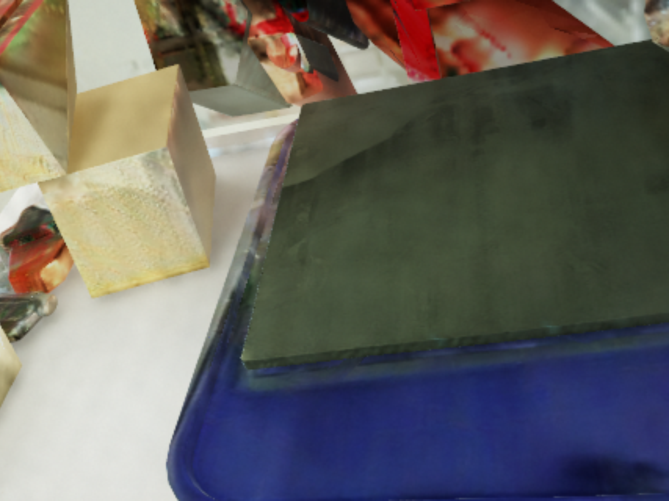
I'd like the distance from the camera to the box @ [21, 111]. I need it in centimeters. 60.1 cm.
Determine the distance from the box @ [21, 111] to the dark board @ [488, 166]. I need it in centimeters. 31.1 cm.
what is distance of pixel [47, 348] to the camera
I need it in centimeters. 66.8 cm.
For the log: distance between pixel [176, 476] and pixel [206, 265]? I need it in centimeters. 24.7 cm.
